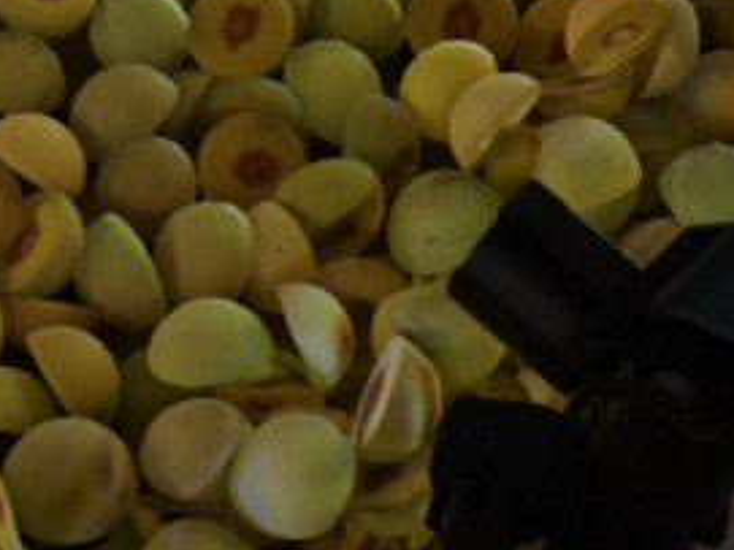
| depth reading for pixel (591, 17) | 0.89 m |
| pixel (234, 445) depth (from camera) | 0.79 m |
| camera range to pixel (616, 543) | 0.64 m |
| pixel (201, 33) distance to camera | 0.92 m |
